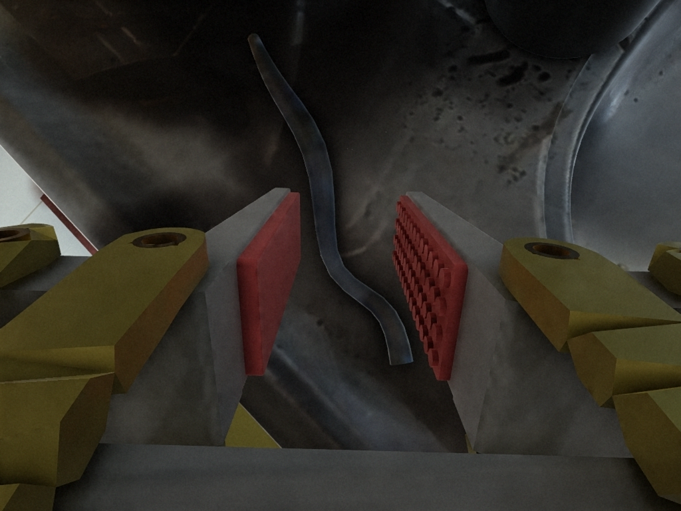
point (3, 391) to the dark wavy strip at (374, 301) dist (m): 0.131
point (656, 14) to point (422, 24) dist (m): 0.109
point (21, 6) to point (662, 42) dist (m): 0.401
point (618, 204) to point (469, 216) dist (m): 0.170
